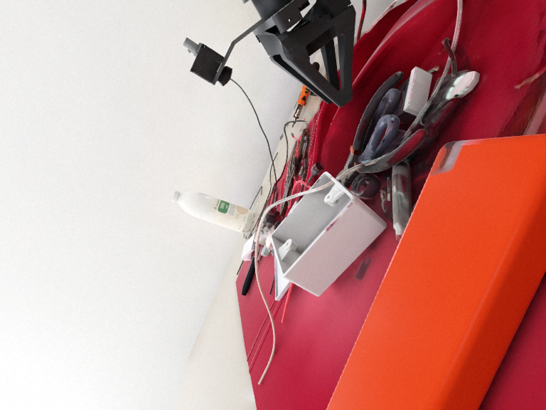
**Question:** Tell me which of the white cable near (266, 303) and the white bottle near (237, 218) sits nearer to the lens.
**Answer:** It's the white cable.

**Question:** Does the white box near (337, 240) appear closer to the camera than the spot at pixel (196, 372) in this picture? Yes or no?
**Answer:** yes

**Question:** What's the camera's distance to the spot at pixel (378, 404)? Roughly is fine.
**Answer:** 17 centimetres, roughly.

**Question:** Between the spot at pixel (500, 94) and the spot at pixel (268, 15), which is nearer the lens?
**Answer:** The spot at pixel (500, 94) is in front.

